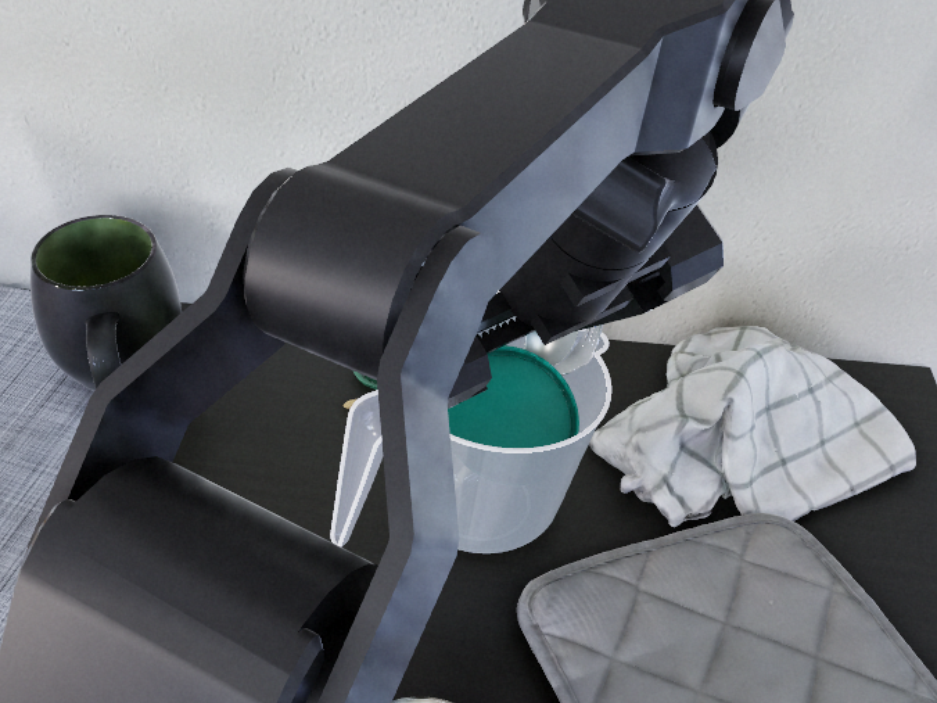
Question: Not the length, the width: how wide is the checked towel? A rough figure will do.
Answer: Around 15 centimeters across.

Question: Estimate the distance between the camera and the checked towel. A rough figure will do.
Answer: Maybe 66 centimeters.

